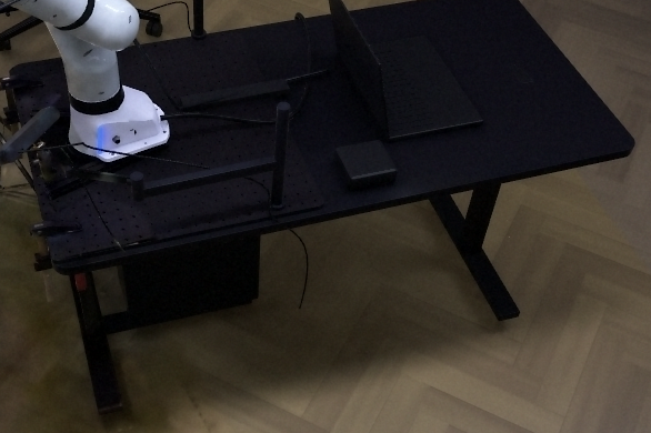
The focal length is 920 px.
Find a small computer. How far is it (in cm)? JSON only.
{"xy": [352, 158], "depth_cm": 206.4}
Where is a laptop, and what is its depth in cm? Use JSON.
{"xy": [401, 80], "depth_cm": 228.7}
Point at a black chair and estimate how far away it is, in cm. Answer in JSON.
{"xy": [28, 24], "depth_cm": 345.5}
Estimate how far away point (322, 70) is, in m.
2.297
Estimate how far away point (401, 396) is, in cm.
258.7
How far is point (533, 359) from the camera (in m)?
2.687
